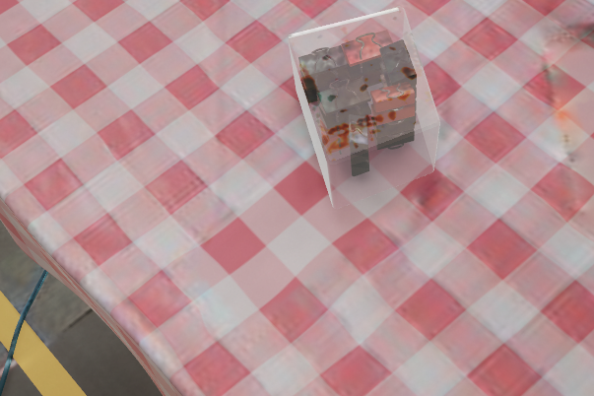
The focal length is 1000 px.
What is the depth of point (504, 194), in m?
0.656
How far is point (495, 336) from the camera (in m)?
0.601
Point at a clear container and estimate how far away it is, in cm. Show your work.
Location: (378, 127)
Edge pixels: (341, 21), (393, 186)
Apparent span = √((393 − 341)² + (186 − 21)²) = 173 px
Actual span ≈ 11.8 cm
Depth = focal length × actual span / apparent span = 1000 × 11.8 / 173 = 68.2 cm
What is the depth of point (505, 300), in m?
0.613
